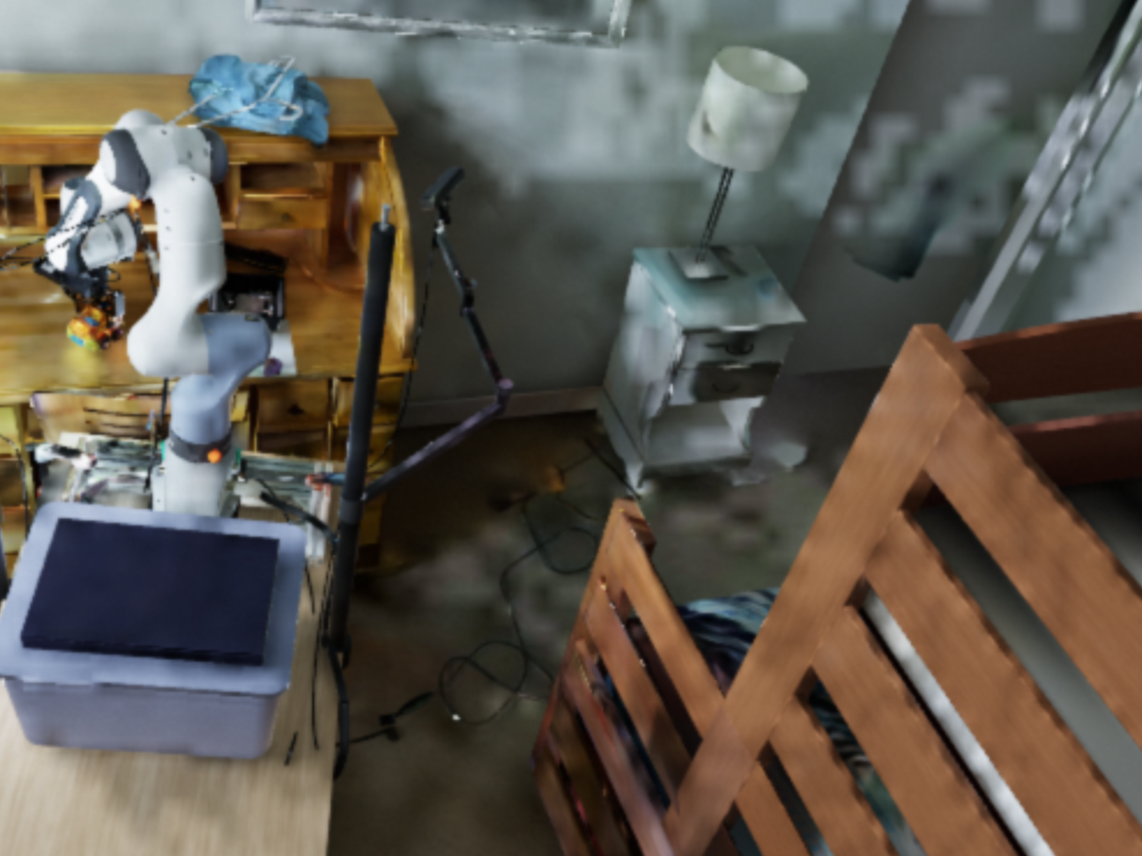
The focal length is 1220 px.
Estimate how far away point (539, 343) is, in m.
3.87
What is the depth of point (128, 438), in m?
2.66
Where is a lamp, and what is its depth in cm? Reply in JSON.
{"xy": [729, 137], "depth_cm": 320.5}
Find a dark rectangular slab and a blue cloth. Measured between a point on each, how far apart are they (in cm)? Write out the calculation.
Dark rectangular slab: at (102, 584), depth ≈ 195.3 cm
Blue cloth: at (246, 77), depth ≈ 267.0 cm
Gap in the image plane ≈ 108.6 cm
Depth gap = 267.0 − 195.3 = 71.7 cm
Total distance = √(gap in the image plane² + depth gap²) = √(108.6² + 71.7²) = 130.1 cm
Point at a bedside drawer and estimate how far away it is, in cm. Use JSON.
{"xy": [696, 387], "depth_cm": 362.1}
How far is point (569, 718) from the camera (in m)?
2.79
